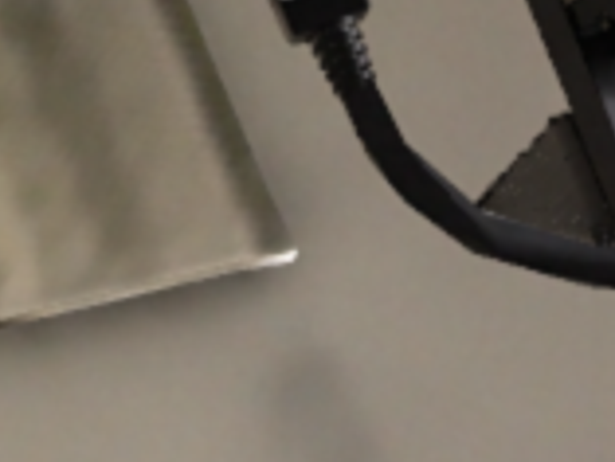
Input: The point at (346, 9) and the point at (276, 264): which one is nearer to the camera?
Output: point at (346, 9)
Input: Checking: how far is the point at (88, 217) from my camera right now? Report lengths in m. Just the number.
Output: 1.37
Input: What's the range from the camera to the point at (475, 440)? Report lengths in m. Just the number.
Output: 1.38
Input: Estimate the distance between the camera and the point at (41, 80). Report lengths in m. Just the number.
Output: 1.37
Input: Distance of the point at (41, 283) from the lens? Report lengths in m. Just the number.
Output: 1.36
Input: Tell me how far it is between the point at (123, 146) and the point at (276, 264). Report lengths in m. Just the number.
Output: 0.03
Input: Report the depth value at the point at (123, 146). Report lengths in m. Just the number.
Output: 1.37
